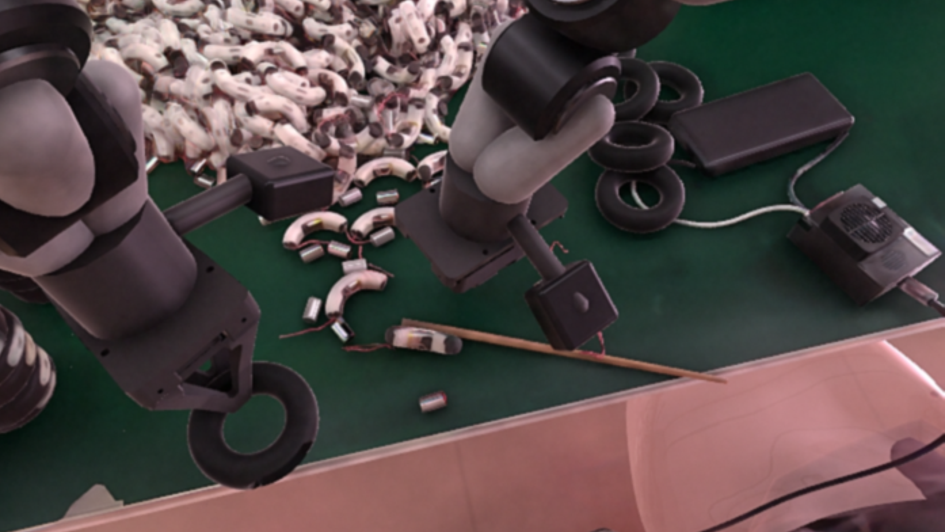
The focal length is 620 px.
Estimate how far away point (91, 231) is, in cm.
24.6
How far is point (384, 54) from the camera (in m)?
0.619
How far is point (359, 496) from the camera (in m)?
1.134
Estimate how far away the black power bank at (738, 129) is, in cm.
58.9
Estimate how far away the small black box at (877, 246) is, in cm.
48.4
